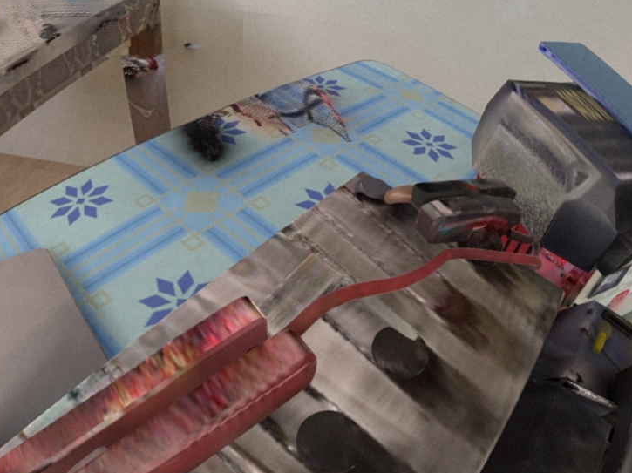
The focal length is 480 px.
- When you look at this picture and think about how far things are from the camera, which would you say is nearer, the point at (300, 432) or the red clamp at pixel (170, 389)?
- The red clamp at pixel (170, 389)
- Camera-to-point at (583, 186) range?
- Approximately 29.8cm
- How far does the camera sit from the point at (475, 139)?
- Approximately 40.4cm
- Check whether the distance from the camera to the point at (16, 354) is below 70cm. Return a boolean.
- True
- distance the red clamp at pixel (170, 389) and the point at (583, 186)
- Approximately 29.9cm
